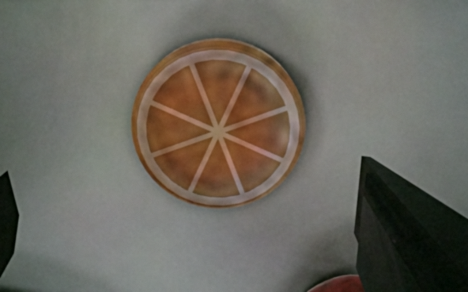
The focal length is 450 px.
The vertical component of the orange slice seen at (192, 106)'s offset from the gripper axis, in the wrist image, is one centimetre up.
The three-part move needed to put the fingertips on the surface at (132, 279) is three centimetres left, seven centimetres down and five centimetres forward.
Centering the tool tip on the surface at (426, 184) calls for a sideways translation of eight centimetres right.
